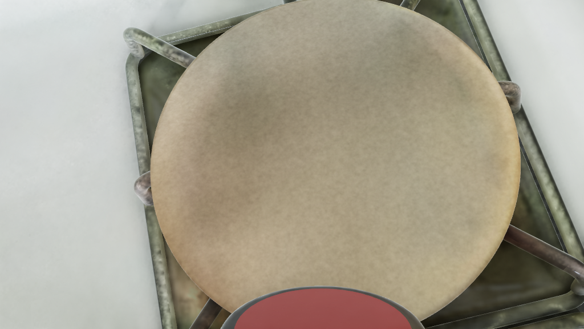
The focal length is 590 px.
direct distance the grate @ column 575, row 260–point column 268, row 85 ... 16.9 cm.
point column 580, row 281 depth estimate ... 27.0 cm.
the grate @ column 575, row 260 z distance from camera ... 26.7 cm.
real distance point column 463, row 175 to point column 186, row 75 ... 15.2 cm.
